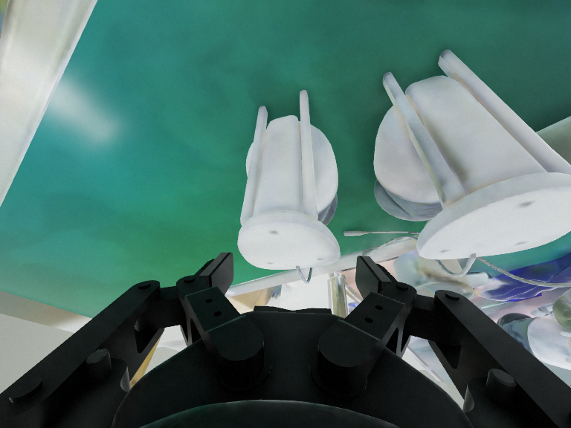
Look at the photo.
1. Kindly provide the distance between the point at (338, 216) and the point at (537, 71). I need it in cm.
Best guess: 23.1 cm.
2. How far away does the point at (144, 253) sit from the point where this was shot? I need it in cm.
It's roughly 45.3 cm from the lens.
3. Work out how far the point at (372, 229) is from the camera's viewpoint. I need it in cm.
Estimated at 33.5 cm.
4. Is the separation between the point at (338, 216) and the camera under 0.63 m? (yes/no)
yes
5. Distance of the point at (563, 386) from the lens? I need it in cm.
Close to 5.2 cm.
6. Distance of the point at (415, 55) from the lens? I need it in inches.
6.9 in from the camera.
